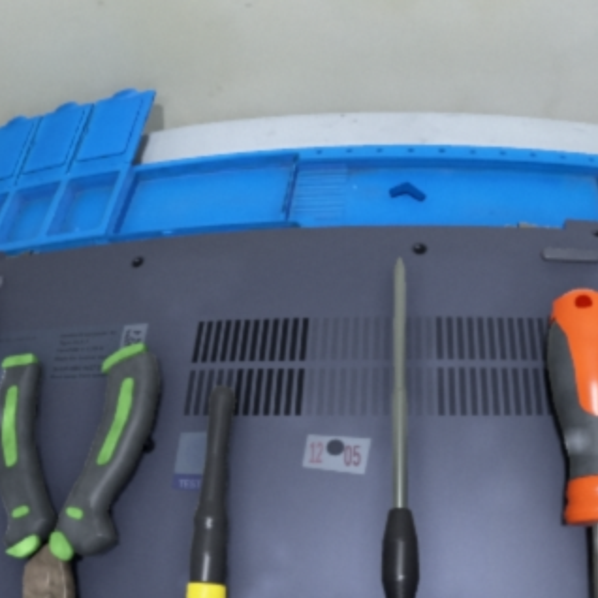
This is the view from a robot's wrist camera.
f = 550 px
1. Who's farther from the camera here, pixel (565,352) or pixel (42,433)?
pixel (42,433)
2. I'd like to know the distance between pixel (168,179) and pixel (42,433). Answer in m. Digits only.
0.152
3. i need the depth for pixel (313,427)
Answer in m. Digits only.
0.186
4. What is the distance between pixel (313,427) and pixel (134,482), measured point to point (m)? Digits only.
0.069
5. Estimate how far pixel (59,377) lies from pixel (292,239) in the physical scene. Answer in m. Digits only.
0.114
6. Distance from camera to pixel (168,179): does it exceed 0.49 m?
No.
7. State how much farther from the camera pixel (59,377) is than pixel (134,482). Answer in m. Digits only.
0.031
8. Report the depth value at pixel (292,239). Answer in m. Digits only.
0.233
